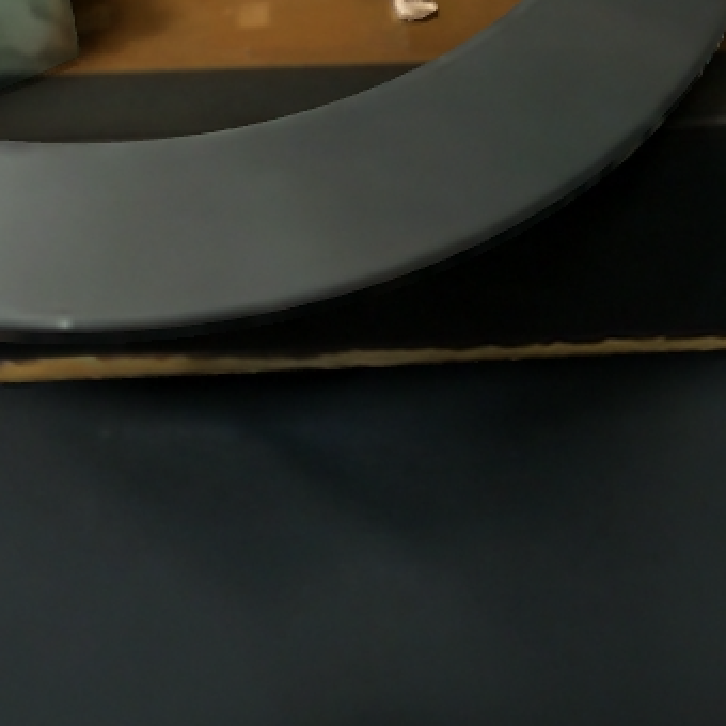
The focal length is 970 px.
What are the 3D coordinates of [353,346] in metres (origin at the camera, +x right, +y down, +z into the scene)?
(-0.002, -0.003, 0.193)

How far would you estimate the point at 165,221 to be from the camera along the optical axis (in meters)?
0.13

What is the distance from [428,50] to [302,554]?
0.09 meters

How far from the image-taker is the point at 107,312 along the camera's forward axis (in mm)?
123

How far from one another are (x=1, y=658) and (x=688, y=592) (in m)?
0.13

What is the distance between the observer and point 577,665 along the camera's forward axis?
0.17 metres

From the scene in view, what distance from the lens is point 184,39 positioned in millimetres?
159

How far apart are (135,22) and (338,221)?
0.194 feet

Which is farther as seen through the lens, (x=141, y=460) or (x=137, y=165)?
(x=141, y=460)

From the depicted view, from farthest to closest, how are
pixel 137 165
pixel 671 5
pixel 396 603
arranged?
pixel 396 603
pixel 671 5
pixel 137 165

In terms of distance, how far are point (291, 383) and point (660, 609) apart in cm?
8.4

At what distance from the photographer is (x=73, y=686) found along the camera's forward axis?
17.1 cm

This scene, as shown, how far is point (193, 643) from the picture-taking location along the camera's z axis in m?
0.17

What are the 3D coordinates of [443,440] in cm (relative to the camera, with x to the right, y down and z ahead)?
(1.6, 1.6, 19.4)

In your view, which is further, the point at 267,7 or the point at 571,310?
the point at 571,310

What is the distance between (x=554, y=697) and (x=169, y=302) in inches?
4.02

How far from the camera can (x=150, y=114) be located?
0.496 feet

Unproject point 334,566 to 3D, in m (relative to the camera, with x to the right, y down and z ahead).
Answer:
(-0.005, 0.039, 0.182)

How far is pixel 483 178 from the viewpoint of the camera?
0.13 m

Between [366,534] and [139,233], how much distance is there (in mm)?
83

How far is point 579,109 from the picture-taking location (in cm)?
14.0

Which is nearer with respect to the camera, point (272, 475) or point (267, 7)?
point (267, 7)

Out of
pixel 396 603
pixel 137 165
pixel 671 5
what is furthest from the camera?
pixel 396 603
